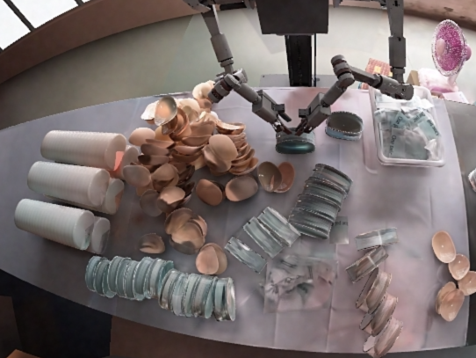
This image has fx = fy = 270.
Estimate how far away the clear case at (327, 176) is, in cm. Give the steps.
Real size ~ 15.1 cm
Edge pixels: (314, 169), (349, 189)
Size in pixels = sqrt((349 - 314)**2 + (189 - 169)**2) = 40 px
Depth = focal length * real size / size in pixels = 270 * 15.1 / 40 = 101.9 cm
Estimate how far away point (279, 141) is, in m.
1.064
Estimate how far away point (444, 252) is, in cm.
90.6
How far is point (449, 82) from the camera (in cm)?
137.2
